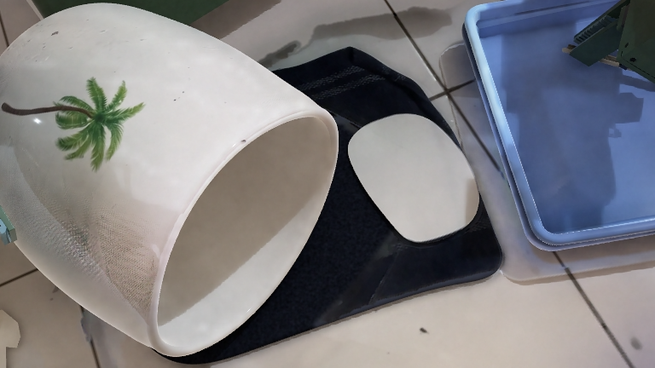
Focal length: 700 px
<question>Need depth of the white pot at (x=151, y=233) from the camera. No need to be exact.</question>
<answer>Close to 43 cm.</answer>
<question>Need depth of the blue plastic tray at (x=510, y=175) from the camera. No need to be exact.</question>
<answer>Close to 62 cm.</answer>
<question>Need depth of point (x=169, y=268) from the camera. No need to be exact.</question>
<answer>Close to 62 cm.</answer>
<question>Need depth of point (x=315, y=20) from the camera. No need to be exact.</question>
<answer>Close to 77 cm.</answer>
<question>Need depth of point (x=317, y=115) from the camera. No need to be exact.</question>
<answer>Close to 50 cm.</answer>
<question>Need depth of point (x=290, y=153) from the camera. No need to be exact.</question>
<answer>Close to 60 cm.</answer>
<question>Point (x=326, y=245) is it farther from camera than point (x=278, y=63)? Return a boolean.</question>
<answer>false</answer>
